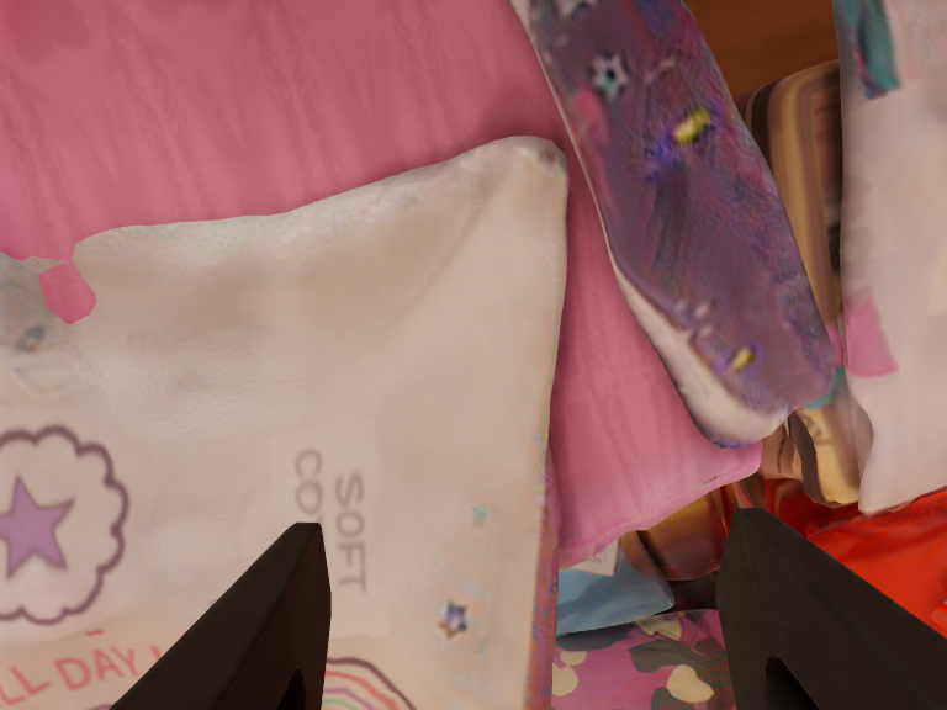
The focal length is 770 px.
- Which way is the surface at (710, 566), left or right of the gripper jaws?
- right
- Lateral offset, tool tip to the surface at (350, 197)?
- left by 3.4 cm
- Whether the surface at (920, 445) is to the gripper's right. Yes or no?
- yes
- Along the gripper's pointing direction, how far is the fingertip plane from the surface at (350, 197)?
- 10.6 cm
